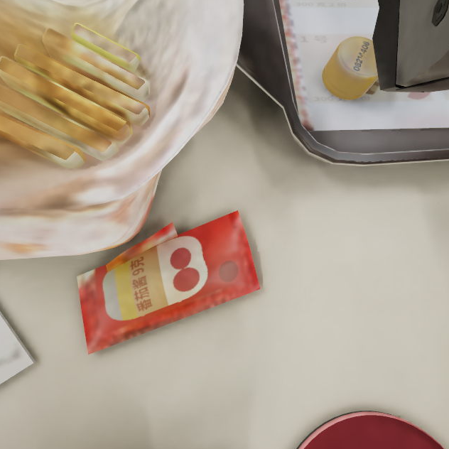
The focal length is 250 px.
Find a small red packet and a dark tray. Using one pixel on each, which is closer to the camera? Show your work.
Small red packet: pixel (132, 298), depth: about 11.1 cm
Dark tray: pixel (261, 28), depth: about 14.0 cm
Comparison: 11.1 < 14.0
Answer: small red packet
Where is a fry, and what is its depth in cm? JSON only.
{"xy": [65, 127], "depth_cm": 10.4}
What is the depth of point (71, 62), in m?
0.112
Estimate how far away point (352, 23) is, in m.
0.167
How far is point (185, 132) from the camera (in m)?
0.100
